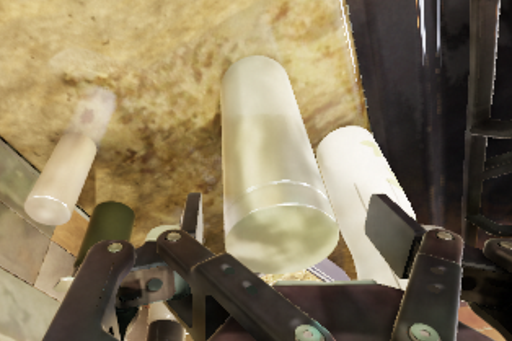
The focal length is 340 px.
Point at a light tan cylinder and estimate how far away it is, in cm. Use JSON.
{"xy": [64, 178], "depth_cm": 25.5}
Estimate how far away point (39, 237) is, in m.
0.303
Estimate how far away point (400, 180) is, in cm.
33.5
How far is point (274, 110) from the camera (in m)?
0.199
